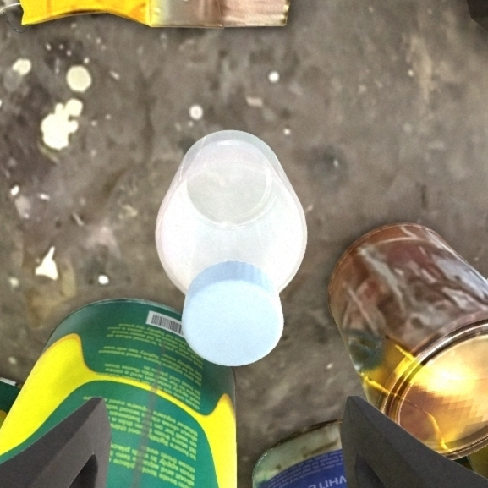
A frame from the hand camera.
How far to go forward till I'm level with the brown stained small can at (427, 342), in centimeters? Estimated 7.6 cm.
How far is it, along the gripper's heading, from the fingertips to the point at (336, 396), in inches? Approximately 8.1 in.
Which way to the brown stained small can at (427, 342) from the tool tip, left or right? It's right for the brown stained small can at (427, 342).
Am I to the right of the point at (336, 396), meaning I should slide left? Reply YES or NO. NO
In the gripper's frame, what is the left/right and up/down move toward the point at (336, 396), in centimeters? The in-plane displacement from the gripper axis to the point at (336, 396) amounts to 9.8 cm right and 18.3 cm down.
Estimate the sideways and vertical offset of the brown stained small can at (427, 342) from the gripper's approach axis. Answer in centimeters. Aligning the claw with the brown stained small can at (427, 342) in the tool frame takes 9.4 cm right and 3.4 cm down.
